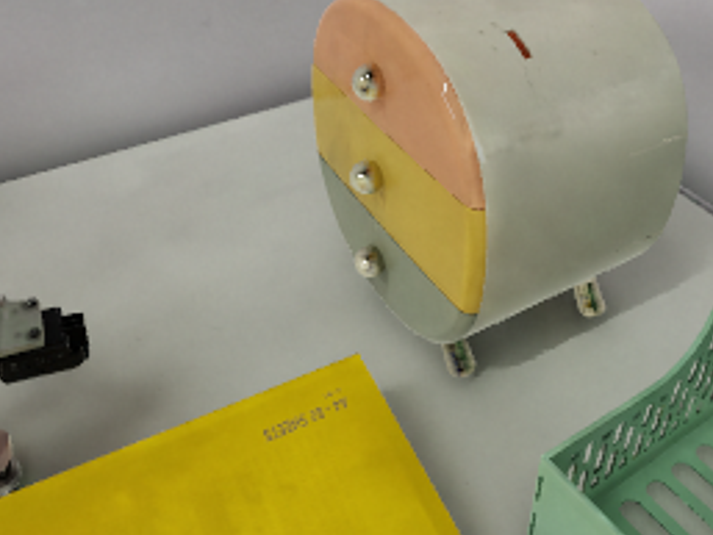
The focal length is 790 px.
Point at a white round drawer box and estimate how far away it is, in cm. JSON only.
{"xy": [495, 131], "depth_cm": 44.1}
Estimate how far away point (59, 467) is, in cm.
51.2
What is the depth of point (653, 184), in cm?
51.4
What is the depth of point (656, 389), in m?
0.446
